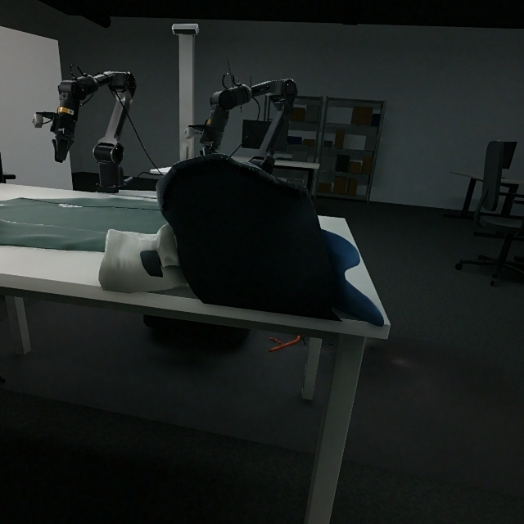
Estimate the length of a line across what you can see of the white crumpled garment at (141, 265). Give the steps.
Physical size ≈ 9.8 cm
Opposite edges: (139, 233), (144, 291)
Size in the image = √((144 − 139)² + (291 − 233)²) = 58 px
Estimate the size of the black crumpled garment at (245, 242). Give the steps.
Physical size ≈ 23.1 cm
Opposite edges: (222, 154), (264, 311)
Size in the image = √((264 − 222)² + (311 − 154)²) = 163 px
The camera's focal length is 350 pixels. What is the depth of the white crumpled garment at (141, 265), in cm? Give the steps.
Depth = focal length × physical size ÷ size in the image = 350 × 9.8 ÷ 58 = 59.1 cm
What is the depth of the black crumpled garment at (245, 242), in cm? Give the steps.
Depth = focal length × physical size ÷ size in the image = 350 × 23.1 ÷ 163 = 49.6 cm
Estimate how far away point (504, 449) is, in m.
1.254
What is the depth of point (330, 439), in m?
0.634
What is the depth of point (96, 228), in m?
0.869
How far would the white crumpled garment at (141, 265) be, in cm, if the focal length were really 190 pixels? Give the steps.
Depth = focal length × physical size ÷ size in the image = 190 × 9.8 ÷ 58 = 32.1 cm
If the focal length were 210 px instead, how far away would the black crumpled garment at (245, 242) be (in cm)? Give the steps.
Depth = focal length × physical size ÷ size in the image = 210 × 23.1 ÷ 163 = 29.8 cm
